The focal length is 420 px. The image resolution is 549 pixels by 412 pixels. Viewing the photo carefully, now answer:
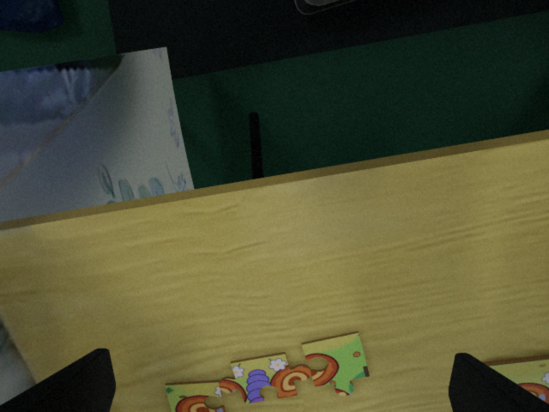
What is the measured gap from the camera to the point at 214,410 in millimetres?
333

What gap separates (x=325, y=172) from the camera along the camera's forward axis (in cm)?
26.4

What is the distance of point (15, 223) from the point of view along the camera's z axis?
0.29m

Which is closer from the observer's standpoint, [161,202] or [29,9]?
[161,202]

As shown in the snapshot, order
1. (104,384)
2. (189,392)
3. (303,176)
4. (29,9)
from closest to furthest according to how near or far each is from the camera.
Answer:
(104,384), (303,176), (189,392), (29,9)

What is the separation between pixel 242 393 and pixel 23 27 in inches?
34.84

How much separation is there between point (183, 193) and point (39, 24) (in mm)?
800

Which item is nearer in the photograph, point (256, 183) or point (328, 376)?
point (256, 183)

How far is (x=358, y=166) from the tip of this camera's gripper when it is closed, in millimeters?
176

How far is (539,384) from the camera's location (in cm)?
31.5

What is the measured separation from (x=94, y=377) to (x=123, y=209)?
7.24 inches

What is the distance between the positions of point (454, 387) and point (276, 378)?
23.2cm

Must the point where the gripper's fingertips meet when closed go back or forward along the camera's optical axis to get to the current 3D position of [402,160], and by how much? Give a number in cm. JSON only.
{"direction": "forward", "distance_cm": 14.7}

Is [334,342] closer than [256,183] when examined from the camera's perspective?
No

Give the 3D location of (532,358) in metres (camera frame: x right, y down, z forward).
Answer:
(0.189, 0.112, 0.306)

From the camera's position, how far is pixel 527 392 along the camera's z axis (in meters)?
0.08

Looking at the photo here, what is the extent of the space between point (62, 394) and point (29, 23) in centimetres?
97.9

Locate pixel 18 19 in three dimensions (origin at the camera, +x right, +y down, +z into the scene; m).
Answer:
(-0.513, -0.374, 0.837)

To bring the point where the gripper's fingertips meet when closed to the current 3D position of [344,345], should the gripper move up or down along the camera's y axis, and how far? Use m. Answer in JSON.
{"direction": "down", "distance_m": 0.059}

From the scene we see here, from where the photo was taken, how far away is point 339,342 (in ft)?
1.00

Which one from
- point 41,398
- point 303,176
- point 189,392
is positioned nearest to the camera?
point 41,398

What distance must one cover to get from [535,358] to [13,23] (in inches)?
40.34

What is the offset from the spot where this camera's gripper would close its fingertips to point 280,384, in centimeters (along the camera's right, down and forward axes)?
(0.3, 9.4, 21.0)

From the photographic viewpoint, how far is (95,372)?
0.10 m

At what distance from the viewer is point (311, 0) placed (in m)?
0.73

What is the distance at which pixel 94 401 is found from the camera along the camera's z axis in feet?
0.33

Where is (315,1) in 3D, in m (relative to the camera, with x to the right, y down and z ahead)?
(0.071, -0.357, 0.729)
